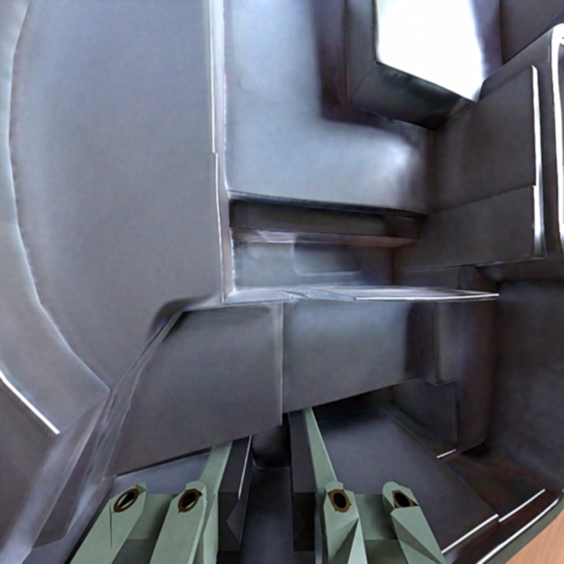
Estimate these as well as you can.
Operator: Need to know if the spot at [398, 52] is further from the camera than the spot at [153, 121].
Robot: yes
Operator: Is distance camera to the spot at [327, 109] smaller than 0.23 metres?
Robot: yes
Operator: What's the as-the-crow-flies distance from the spot at [398, 52] to the spot at [265, 175]?
Robot: The spot at [265, 175] lies at a distance from the spot at [398, 52] of about 0.089 metres.
